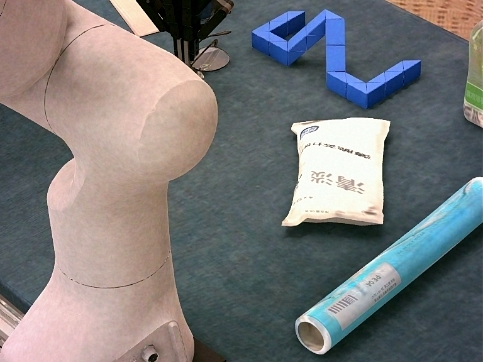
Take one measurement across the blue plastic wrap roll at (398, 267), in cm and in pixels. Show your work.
Physical size ≈ 4.3 cm
Endpoints: (384, 250), (410, 282)
Size in the image = sqrt((410 - 384)^2 + (282 - 250)^2) = 41 px
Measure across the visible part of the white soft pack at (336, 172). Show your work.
Physical size ≈ 9.6 cm
Endpoints: (298, 170), (382, 176)
Size in the image = sqrt((382 - 298)^2 + (176 - 170)^2) = 84 px
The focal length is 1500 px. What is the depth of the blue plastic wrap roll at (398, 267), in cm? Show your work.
Depth = focal length * physical size / size in the image = 1500 * 4.3 / 41 = 157.3 cm
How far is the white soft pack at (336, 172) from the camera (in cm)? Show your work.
Depth = focal length * physical size / size in the image = 1500 * 9.6 / 84 = 171.4 cm
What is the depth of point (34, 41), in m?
1.16
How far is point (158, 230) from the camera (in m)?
1.39
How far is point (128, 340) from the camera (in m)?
1.42
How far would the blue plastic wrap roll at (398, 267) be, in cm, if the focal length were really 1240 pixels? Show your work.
Depth = focal length * physical size / size in the image = 1240 * 4.3 / 41 = 130.0 cm
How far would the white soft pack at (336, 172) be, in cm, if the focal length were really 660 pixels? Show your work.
Depth = focal length * physical size / size in the image = 660 * 9.6 / 84 = 75.4 cm
